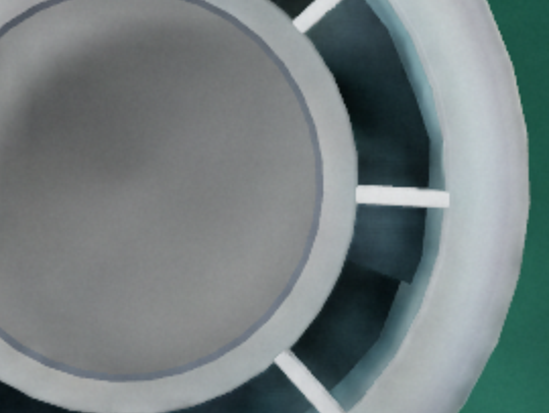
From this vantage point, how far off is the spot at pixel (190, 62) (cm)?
The camera is 10.6 cm from the spot at pixel (190, 62).
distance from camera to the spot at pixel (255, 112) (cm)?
Maybe 10.6 cm.
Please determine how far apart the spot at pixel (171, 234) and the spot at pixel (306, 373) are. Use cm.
Somewhere around 1.4 cm.
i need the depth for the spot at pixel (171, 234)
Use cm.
Somewhere near 10.6 cm.
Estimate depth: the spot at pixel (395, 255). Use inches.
The camera is 4.7 in from the spot at pixel (395, 255).
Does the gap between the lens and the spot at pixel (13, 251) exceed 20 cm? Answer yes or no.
No.
